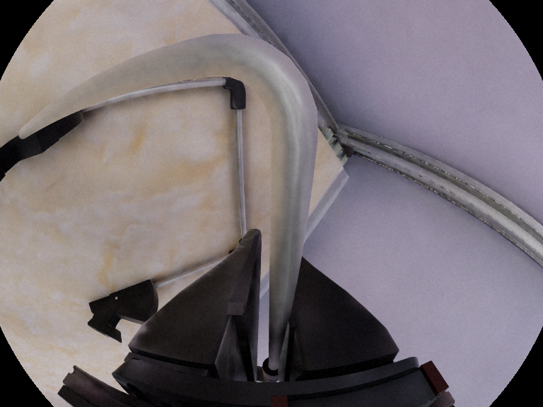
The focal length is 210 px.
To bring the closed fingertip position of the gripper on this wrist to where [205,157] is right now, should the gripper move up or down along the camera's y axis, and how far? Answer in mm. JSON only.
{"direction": "up", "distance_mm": 59}

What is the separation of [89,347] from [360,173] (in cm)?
42.1

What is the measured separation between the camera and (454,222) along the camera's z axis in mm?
166

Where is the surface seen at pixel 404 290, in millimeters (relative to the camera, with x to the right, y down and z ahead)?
(146, 96, 178)

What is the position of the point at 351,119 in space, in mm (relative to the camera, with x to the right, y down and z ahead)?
(111, -116, 252)

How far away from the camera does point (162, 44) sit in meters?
0.082

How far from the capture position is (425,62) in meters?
0.094

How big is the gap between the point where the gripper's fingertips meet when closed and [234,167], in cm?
7.9

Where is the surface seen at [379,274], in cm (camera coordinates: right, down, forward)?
(12.3, 8.1, 20.3)

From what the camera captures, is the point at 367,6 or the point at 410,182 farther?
the point at 410,182

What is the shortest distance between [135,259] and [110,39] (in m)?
0.156

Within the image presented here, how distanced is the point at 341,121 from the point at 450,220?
203 millimetres

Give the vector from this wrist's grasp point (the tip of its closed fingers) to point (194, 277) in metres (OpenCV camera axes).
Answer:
(-0.074, 0.046, 0.078)

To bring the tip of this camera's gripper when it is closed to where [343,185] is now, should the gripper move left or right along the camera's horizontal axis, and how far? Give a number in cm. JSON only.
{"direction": "right", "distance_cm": 10.0}

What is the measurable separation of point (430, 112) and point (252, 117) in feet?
0.530

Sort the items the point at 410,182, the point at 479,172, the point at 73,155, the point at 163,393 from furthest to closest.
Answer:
the point at 410,182 > the point at 479,172 > the point at 73,155 > the point at 163,393

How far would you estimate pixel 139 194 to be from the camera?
0.390 ft

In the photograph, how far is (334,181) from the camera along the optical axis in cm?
25.2

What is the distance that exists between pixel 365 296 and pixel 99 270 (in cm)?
26.5

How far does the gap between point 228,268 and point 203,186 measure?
9.9 centimetres

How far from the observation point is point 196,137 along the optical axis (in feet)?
0.415

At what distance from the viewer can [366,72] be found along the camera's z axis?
15.2cm

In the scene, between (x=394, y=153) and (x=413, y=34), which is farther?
(x=394, y=153)

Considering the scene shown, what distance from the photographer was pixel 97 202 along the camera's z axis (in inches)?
3.96

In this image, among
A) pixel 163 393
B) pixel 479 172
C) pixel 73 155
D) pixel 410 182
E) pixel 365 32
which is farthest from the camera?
pixel 410 182

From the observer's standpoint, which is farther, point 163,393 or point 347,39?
point 347,39

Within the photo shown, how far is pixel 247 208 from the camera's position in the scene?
0.184 meters
